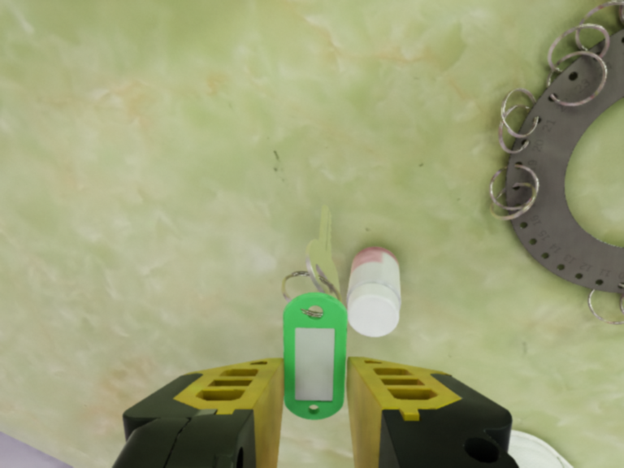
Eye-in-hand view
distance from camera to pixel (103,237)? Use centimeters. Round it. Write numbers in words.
twenty-seven centimetres
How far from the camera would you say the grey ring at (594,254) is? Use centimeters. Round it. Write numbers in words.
twenty-two centimetres
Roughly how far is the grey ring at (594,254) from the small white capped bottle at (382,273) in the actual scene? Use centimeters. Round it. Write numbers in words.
eleven centimetres
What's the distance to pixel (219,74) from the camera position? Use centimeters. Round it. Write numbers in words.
twenty-one centimetres
